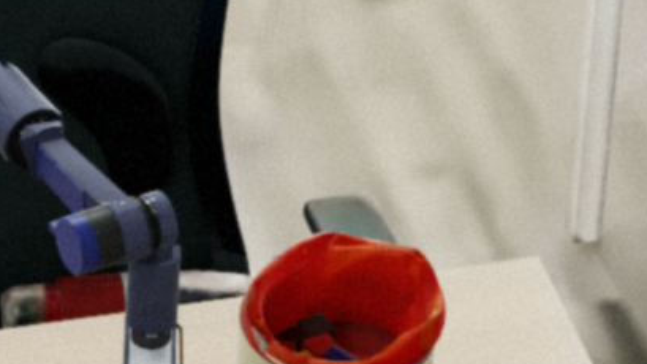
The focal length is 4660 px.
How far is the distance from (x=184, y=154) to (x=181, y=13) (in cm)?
15.6

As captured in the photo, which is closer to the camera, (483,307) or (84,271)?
(84,271)

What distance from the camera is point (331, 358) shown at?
14.571 ft

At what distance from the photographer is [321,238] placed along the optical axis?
4465mm

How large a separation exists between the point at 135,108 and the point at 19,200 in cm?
16.4

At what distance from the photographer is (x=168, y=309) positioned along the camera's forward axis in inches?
166.02

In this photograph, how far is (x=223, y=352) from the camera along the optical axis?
4.682 metres

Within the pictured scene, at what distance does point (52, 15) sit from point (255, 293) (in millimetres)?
766

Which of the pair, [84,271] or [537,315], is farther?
[537,315]

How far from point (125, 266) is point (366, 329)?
2.274 ft

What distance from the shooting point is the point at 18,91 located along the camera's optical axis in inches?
168.72

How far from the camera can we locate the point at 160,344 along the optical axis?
13.926 feet

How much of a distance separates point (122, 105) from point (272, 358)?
773 millimetres

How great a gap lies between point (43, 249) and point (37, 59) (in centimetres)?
21.9

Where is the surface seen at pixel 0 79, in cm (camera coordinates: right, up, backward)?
(-29.7, 9.4, -430.1)

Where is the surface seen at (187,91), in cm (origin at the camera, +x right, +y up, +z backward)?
(-14.9, 10.0, -511.3)

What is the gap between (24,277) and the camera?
517.0 cm

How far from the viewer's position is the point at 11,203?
5.109 m

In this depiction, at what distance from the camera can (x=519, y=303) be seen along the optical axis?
4.770m

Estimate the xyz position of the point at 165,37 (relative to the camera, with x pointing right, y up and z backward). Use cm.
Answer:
(-17.3, 15.8, -510.3)
